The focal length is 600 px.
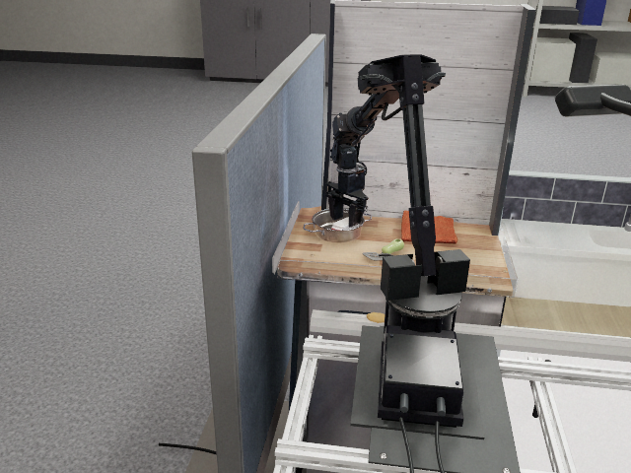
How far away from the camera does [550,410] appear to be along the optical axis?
769 millimetres

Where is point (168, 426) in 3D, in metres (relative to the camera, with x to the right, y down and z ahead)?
(-0.371, 0.478, 1.518)

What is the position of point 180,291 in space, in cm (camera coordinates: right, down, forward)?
(-46.6, 18.9, 208.6)

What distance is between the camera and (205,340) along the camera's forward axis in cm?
183.8

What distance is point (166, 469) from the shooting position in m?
1.40

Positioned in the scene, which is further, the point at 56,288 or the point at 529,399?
the point at 56,288

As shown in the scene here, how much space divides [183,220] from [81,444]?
127.4cm

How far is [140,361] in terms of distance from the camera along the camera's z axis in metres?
1.75

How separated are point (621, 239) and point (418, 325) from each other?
647mm

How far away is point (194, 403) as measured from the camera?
1593 millimetres

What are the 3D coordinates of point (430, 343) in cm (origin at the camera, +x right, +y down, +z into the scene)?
(14.0, 13.1, 73.7)

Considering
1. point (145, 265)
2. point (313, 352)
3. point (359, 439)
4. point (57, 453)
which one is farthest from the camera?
point (145, 265)

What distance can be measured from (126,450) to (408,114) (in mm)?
1115

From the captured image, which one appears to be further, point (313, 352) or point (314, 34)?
point (314, 34)

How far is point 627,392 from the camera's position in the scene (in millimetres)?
1107

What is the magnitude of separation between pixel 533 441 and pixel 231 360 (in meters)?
0.65

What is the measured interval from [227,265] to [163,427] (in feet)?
2.72

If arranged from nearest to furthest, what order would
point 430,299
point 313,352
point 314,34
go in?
point 430,299
point 313,352
point 314,34

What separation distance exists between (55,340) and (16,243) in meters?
0.74

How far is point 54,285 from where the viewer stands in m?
2.11

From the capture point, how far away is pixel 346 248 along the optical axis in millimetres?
1103

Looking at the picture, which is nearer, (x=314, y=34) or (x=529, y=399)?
(x=529, y=399)

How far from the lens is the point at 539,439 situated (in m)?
1.18
